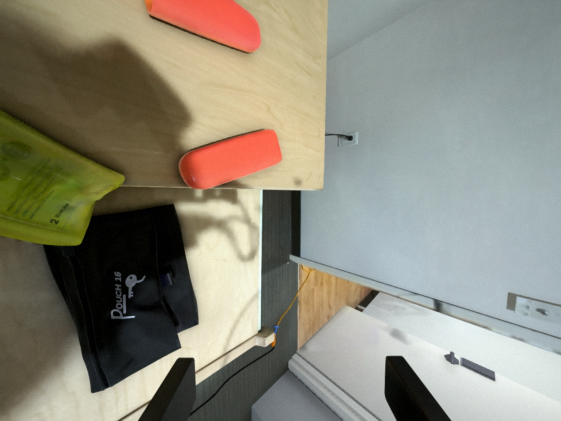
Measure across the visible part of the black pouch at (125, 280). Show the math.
Real size ≈ 16.5 cm
Edges: (104, 214), (153, 362)
Size in pixels = √((153 − 104)² + (362 − 214)²) = 156 px
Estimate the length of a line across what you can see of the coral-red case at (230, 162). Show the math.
Real size ≈ 4.0 cm
Edges: (224, 140), (236, 179)
Size in pixels = √((236 − 224)² + (179 − 140)²) = 41 px
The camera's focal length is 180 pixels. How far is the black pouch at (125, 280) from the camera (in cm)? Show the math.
Depth = focal length × real size ÷ size in pixels = 180 × 16.5 ÷ 156 = 19.0 cm
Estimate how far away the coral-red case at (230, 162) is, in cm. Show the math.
Depth = focal length × real size ÷ size in pixels = 180 × 4.0 ÷ 41 = 17.6 cm
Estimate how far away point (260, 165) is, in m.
0.210
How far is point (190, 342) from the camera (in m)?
0.258
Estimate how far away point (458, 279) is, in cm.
76.2
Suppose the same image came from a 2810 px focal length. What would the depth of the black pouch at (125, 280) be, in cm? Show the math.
Depth = focal length × real size ÷ size in pixels = 2810 × 16.5 ÷ 156 = 297.2 cm
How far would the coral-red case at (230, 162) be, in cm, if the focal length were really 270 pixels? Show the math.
Depth = focal length × real size ÷ size in pixels = 270 × 4.0 ÷ 41 = 26.3 cm
